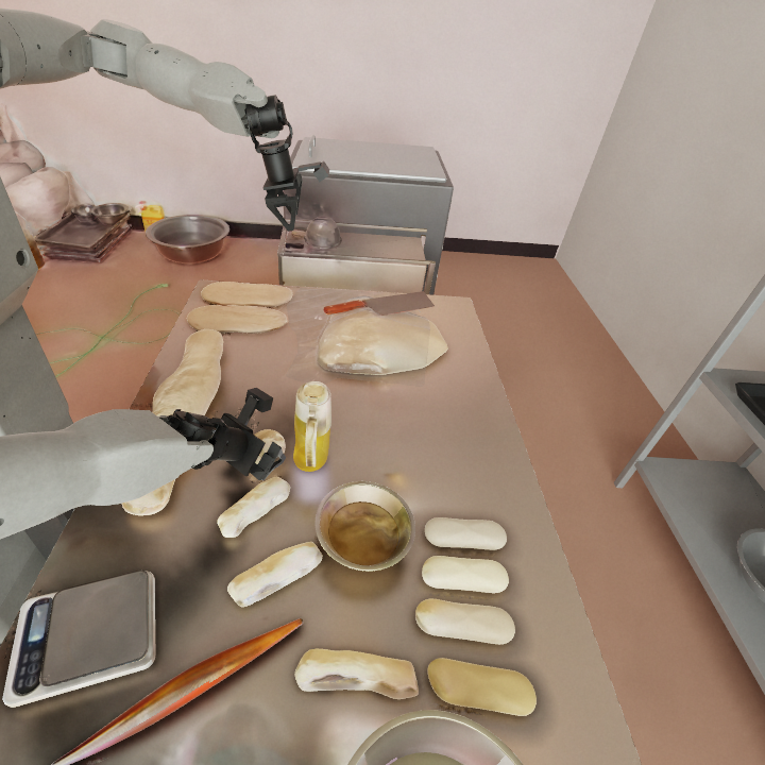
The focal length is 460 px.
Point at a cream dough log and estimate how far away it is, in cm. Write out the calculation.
Pixel: (456, 625)
Opposite edges: (415, 614), (515, 628)
Span in pixels = √((515 − 415)² + (628 − 614)²) = 101 px
Real span ≈ 14.3 cm
Depth = focal length × real span ÷ span in pixels = 460 × 14.3 ÷ 101 = 65.1 cm
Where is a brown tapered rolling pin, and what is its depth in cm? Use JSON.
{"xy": [202, 679], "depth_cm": 57.5}
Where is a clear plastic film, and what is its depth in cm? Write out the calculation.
Pixel: (323, 341)
Opposite edges: (296, 335), (429, 340)
Span in pixels = √((429 − 296)² + (340 − 335)²) = 133 px
Real span ≈ 34.4 cm
Depth = focal length × real span ÷ span in pixels = 460 × 34.4 ÷ 133 = 119.0 cm
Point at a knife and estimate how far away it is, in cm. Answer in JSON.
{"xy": [418, 303], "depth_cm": 123.6}
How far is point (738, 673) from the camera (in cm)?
138.9
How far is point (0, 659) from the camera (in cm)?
60.8
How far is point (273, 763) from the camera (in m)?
0.543
